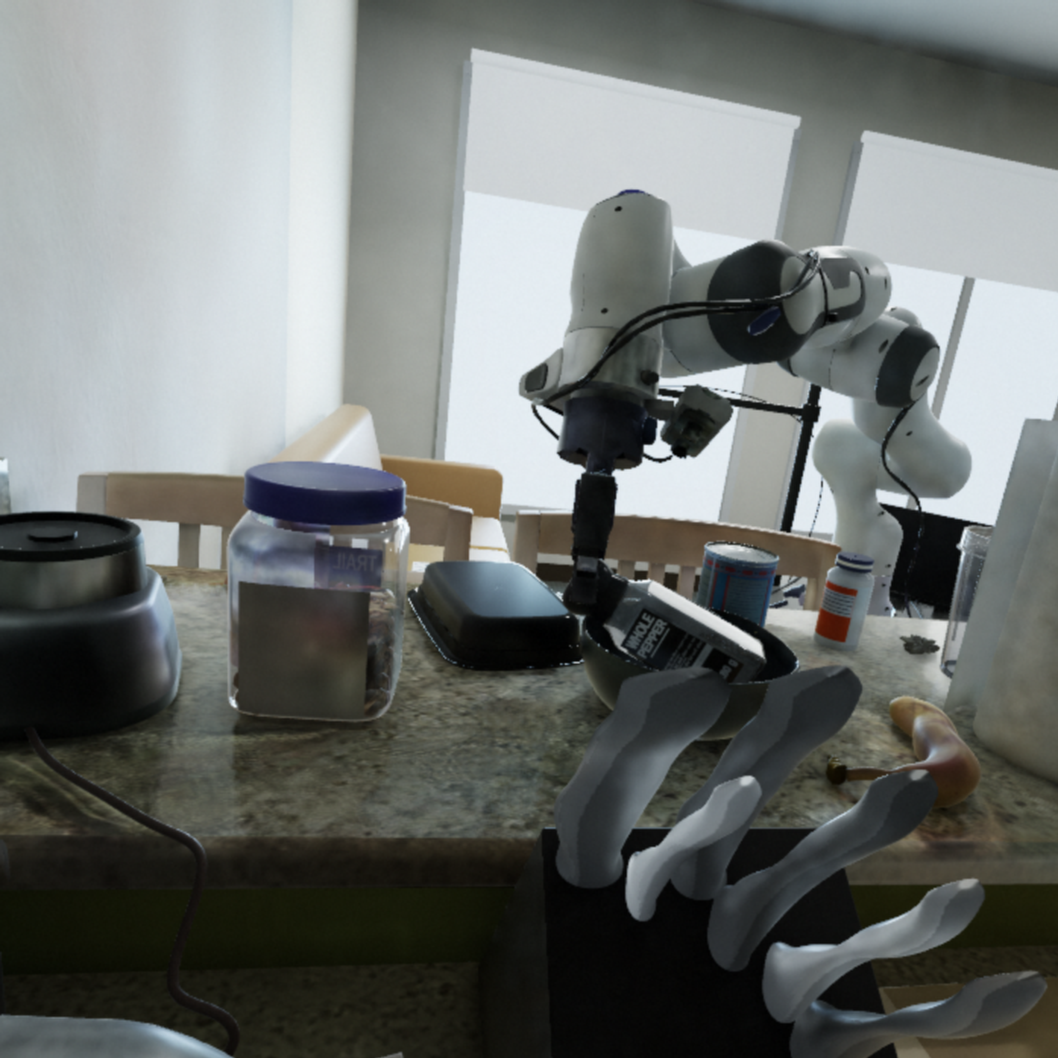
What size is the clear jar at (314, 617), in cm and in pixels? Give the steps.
Actual size ≈ 14.4 cm
Opposite edges: (309, 719), (319, 525)
Size in the image = √((319 - 309)² + (719 - 525)²) = 194 px
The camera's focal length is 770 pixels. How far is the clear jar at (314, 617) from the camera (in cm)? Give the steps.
Depth = focal length × actual size / size in the image = 770 × 14.4 / 194 = 57.2 cm
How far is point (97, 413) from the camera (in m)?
1.044
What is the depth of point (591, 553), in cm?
62.8
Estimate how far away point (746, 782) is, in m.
0.227
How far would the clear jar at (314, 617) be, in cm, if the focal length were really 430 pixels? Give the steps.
Depth = focal length × actual size / size in the image = 430 × 14.4 / 194 = 31.9 cm
